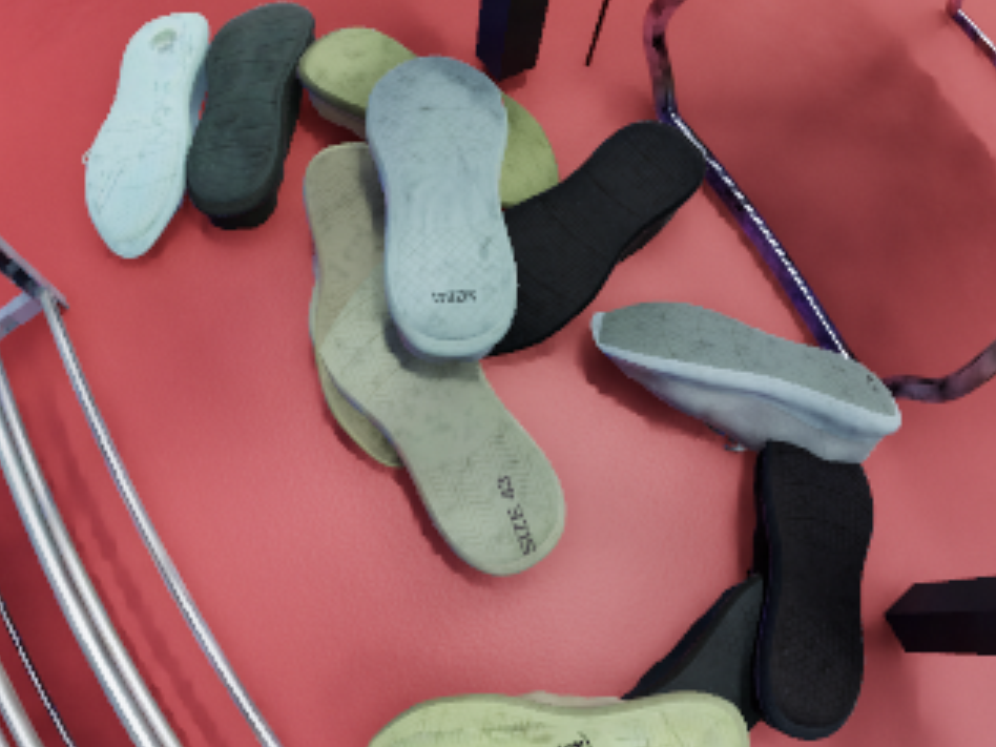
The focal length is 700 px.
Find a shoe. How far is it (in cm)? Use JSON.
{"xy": [817, 414], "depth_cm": 49.6}
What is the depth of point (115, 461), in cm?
45.0
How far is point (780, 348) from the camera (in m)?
0.522
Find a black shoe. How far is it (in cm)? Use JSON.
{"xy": [817, 622], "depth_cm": 44.9}
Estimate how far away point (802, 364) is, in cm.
51.0
